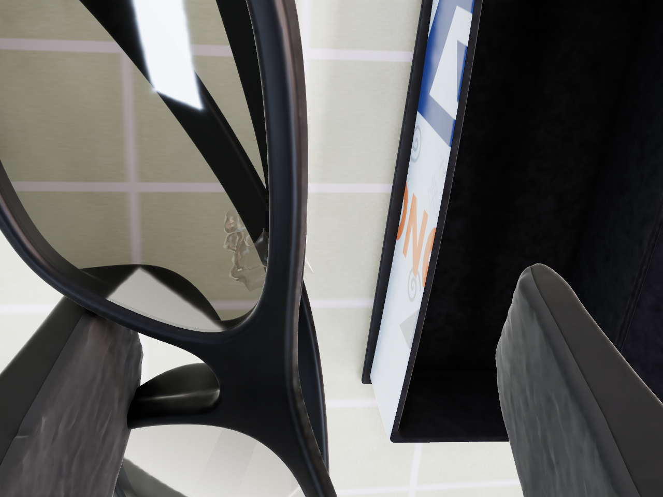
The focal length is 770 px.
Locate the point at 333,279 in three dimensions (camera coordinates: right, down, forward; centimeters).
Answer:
(0.1, 1.0, 24.3)

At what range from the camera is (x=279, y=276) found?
91 mm

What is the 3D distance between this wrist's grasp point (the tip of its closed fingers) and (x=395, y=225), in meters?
0.115

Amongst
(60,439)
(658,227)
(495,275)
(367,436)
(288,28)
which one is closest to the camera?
(288,28)

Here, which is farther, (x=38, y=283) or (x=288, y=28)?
(x=38, y=283)

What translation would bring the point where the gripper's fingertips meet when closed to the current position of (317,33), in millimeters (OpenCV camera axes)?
(-2, -67, 86)

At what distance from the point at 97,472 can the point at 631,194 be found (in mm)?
168

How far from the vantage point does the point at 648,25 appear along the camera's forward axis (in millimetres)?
214

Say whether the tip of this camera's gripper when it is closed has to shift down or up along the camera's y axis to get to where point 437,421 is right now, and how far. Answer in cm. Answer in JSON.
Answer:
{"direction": "down", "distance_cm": 4.4}

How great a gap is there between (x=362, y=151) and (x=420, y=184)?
0.022 m

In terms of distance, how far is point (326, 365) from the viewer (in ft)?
0.842

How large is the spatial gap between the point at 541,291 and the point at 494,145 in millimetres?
125

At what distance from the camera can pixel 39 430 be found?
8.8 centimetres

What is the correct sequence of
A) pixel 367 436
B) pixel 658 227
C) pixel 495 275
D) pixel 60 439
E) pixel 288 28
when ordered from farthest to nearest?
1. pixel 367 436
2. pixel 495 275
3. pixel 658 227
4. pixel 60 439
5. pixel 288 28

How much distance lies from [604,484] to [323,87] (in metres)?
0.154

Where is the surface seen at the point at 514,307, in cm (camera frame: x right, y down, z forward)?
(2.7, 0.9, 11.5)

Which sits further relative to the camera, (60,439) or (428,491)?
(428,491)

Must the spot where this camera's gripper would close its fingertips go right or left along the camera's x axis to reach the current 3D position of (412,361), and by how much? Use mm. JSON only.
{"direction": "right", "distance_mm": 25}

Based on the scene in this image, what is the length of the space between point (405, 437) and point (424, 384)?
2.8 cm

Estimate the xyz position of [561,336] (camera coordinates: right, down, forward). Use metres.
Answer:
(0.030, 0.011, 0.101)

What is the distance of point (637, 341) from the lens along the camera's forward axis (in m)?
0.220

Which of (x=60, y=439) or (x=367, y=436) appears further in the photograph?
(x=367, y=436)

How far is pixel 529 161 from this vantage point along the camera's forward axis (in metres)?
0.232

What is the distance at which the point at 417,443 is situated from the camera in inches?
10.89

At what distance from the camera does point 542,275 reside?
0.113m

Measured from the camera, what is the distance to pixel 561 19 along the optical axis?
21.5 cm

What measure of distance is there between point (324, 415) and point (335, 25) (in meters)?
0.111
